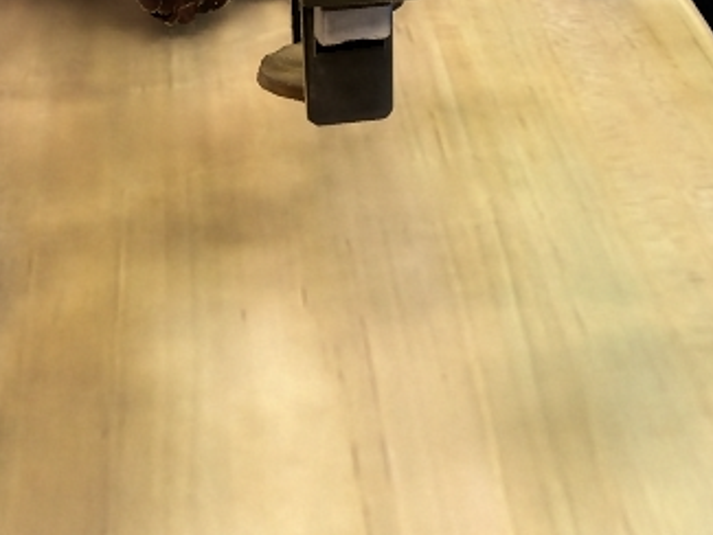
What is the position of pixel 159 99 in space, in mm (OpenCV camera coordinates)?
(-59, -51, 465)

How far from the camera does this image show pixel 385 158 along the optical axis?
432mm

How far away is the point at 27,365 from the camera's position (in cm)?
36.1

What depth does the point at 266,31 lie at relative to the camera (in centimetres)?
49.9

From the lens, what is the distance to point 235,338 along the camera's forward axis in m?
0.367

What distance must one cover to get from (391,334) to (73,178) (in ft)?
0.377

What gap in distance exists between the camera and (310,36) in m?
0.366

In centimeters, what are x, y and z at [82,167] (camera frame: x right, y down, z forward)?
(-7.7, -2.8, 43.4)

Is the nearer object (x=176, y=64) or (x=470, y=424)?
(x=470, y=424)

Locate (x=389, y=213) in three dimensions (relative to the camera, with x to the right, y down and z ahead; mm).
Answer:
(9, -14, 409)

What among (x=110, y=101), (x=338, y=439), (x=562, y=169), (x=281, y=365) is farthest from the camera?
(x=110, y=101)

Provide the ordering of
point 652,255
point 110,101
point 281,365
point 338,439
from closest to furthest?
point 338,439 < point 281,365 < point 652,255 < point 110,101

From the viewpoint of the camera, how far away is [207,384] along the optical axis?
353 millimetres

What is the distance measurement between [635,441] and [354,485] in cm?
6.1

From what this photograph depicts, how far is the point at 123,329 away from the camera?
1.217 feet

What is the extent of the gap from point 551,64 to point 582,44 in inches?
0.64

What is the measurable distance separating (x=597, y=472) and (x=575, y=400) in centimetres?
2.3

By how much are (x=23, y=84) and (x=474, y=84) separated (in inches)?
5.47

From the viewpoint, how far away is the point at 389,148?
43.6 centimetres

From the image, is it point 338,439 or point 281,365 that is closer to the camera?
point 338,439

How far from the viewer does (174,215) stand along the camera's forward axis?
1.350 feet

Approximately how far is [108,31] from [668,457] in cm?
25.6

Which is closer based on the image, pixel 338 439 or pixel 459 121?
pixel 338 439
